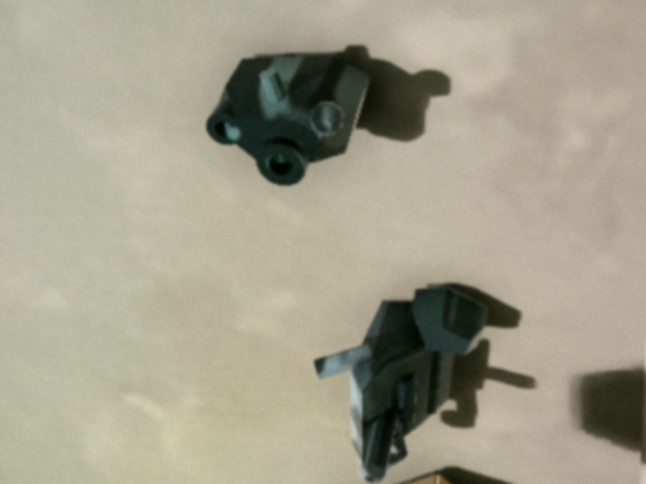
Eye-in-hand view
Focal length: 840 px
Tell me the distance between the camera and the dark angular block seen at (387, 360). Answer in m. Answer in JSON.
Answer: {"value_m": 0.116}
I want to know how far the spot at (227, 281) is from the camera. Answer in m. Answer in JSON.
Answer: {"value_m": 0.133}
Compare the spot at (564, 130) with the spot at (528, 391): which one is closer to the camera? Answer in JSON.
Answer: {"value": "spot at (564, 130)"}
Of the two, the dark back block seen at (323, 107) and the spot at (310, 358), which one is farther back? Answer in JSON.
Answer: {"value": "spot at (310, 358)"}
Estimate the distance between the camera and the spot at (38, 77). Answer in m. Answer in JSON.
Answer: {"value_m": 0.116}
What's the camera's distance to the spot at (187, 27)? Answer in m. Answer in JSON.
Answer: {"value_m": 0.105}
